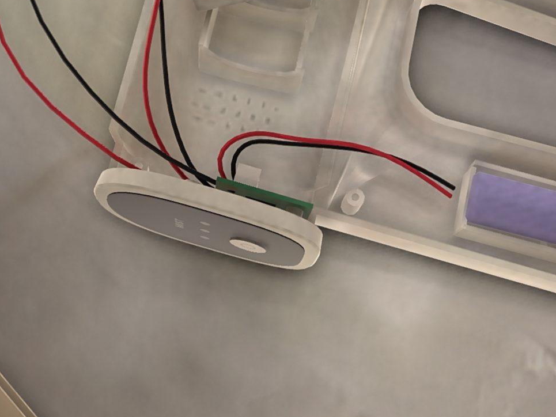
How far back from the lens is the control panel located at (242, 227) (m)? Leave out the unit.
0.246
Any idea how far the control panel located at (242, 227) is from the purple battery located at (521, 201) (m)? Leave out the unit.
0.078
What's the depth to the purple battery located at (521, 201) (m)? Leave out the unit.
0.268
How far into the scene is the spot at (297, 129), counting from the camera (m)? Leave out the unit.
0.294
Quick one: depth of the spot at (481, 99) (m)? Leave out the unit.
0.299
